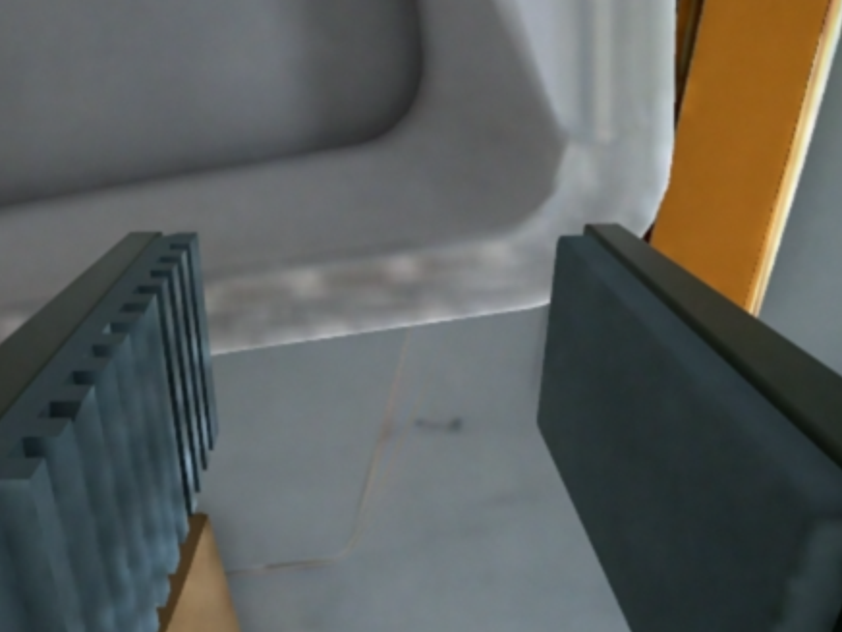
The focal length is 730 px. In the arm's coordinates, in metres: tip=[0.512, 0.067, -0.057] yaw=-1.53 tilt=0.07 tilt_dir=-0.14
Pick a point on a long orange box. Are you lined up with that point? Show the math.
Long orange box: at (757, 136)
Going straight down, the gripper lands at: (364, 266)
Error right in the image ~ 0.090 m
Error up in the image ~ 0.011 m
Image right, in the arm's axes = (cos(yaw), sin(yaw)) = (cos(-1.53), sin(-1.53)) = (0.041, -0.999)
Image up, in the arm's axes = (-sin(yaw), cos(yaw)) = (0.999, 0.041)
Move = error right * image right + error up * image up = 0.090 * (0.041, -0.999) + 0.011 * (0.999, 0.041) = (0.015, -0.089) m
Target = tip + move = (0.512, 0.067) + (0.015, -0.089) = (0.527, -0.022) m
Length of the move = sqrt(0.015**2 + (-0.089)**2) = 0.090 m
Lined up (within 0.02 m)? 0.090 >= 0.02, so no
